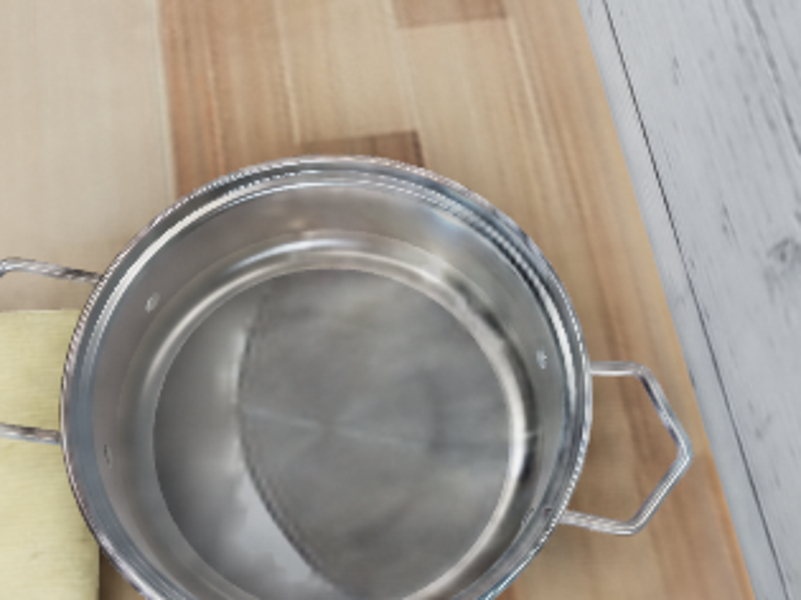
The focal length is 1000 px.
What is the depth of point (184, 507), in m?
0.205
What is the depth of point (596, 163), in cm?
24.1
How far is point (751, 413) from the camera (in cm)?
19.3
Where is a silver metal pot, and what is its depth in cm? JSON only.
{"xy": [362, 336], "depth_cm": 22.0}
